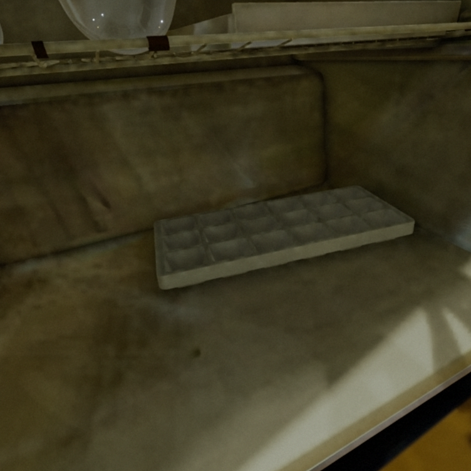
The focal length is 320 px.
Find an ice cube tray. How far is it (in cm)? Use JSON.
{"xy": [344, 209], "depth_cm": 35.3}
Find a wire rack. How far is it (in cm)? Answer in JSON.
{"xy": [151, 40], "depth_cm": 12.9}
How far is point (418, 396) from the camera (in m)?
0.206
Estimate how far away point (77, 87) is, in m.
0.329
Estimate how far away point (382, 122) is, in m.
0.349
